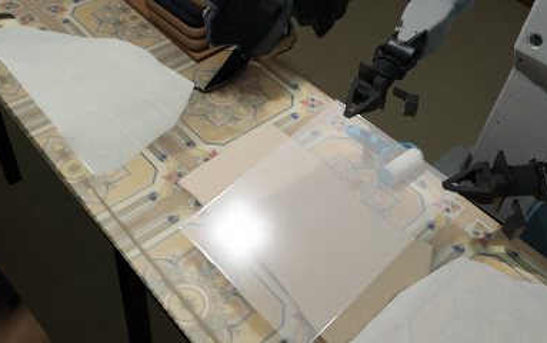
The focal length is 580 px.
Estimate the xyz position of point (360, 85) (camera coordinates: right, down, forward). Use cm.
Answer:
(17.4, -17.3, 115.0)

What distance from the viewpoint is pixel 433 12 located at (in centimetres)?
122.6

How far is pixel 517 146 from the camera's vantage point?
126.5 cm

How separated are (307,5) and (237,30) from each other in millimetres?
288

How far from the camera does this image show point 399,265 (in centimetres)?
106.0

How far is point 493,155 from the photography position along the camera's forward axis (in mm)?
1322

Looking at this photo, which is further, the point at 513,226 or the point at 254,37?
the point at 254,37

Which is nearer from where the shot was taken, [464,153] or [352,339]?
[352,339]

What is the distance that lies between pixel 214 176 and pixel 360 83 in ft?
1.13

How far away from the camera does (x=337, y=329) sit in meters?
0.97

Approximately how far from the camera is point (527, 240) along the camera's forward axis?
5.287 ft

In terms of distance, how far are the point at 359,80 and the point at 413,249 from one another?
0.34m

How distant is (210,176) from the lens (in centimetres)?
115.1

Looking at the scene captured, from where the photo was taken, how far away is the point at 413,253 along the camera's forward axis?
3.543 feet

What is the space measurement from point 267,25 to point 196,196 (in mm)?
373

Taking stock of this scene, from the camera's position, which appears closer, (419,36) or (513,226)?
(513,226)

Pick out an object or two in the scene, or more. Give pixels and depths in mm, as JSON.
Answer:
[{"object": "translucent plastic bag", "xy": [60, 72], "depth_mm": 1257}, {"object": "clear plastic bag", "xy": [322, 223], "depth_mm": 1006}]

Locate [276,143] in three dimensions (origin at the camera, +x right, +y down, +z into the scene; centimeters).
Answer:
(0.5, -6.0, 122.8)
